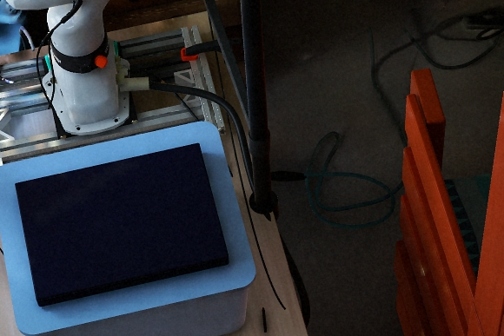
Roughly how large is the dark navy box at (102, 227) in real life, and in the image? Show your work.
Real span ≈ 35.8 cm
Edges: (26, 245), (214, 202)
Span in the image = √((214 − 26)² + (245 − 202)²) = 193 px
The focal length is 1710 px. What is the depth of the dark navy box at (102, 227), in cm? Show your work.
Depth = focal length × real span ÷ span in the image = 1710 × 35.8 ÷ 193 = 317.2 cm
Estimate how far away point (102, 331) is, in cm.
318.6
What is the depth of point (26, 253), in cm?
320.8
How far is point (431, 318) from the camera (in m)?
3.602
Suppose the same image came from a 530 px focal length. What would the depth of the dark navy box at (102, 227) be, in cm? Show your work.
Depth = focal length × real span ÷ span in the image = 530 × 35.8 ÷ 193 = 98.3 cm
